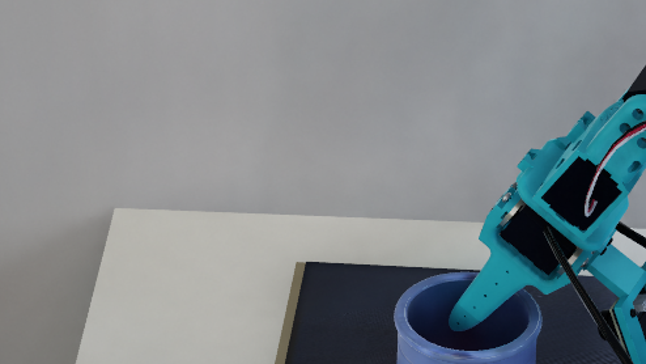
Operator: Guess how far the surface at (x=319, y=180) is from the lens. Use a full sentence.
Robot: Measured from the camera, the surface at (x=319, y=180) is 164 centimetres away.
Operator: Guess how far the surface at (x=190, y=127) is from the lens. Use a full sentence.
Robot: Measured from the camera, the surface at (x=190, y=127) is 163 centimetres away.
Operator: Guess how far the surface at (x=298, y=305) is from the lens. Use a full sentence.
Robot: Measured from the camera, the surface at (x=298, y=305) is 159 centimetres away.
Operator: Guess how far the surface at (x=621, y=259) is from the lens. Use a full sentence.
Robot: Measured from the camera, the surface at (x=621, y=259) is 145 centimetres away.
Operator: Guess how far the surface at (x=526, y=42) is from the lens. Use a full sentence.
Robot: Measured from the camera, the surface at (x=526, y=42) is 159 centimetres away.
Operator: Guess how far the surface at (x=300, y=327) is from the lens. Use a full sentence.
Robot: Measured from the camera, the surface at (x=300, y=327) is 157 centimetres away.
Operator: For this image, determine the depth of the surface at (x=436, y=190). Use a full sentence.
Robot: The picture puts the surface at (x=436, y=190) at a depth of 164 centimetres.
